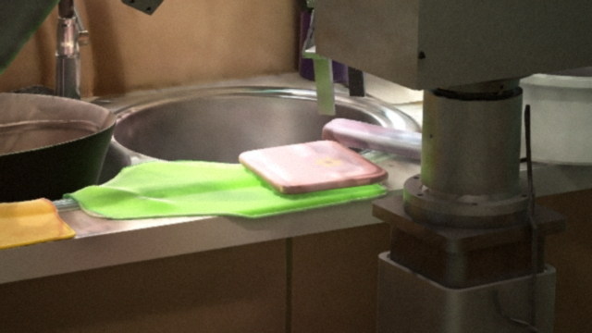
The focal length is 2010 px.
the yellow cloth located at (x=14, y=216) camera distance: 7.5 ft
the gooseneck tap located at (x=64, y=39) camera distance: 8.8 ft
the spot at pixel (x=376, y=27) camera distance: 6.3 ft
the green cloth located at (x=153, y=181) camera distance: 7.9 ft
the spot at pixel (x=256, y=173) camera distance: 7.9 ft
